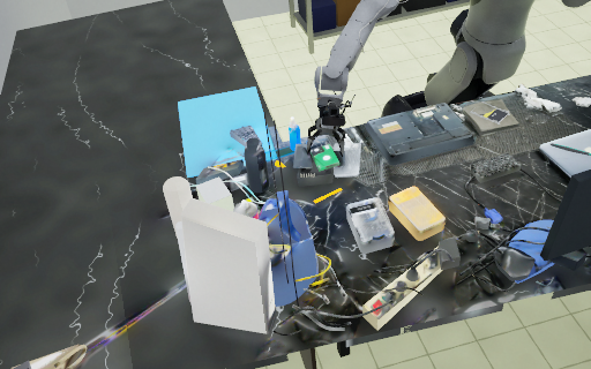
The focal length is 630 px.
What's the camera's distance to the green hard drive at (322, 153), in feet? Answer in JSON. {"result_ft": 6}
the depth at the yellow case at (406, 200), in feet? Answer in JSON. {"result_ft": 6}
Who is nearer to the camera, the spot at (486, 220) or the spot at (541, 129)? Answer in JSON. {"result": "spot at (486, 220)"}
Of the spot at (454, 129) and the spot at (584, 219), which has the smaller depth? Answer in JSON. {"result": "spot at (584, 219)"}
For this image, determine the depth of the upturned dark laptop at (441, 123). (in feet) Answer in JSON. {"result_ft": 7}
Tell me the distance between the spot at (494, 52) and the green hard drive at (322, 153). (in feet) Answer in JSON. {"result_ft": 3}
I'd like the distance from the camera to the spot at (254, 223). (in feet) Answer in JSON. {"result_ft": 4}
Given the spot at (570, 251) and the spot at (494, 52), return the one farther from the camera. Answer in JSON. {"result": "spot at (494, 52)"}
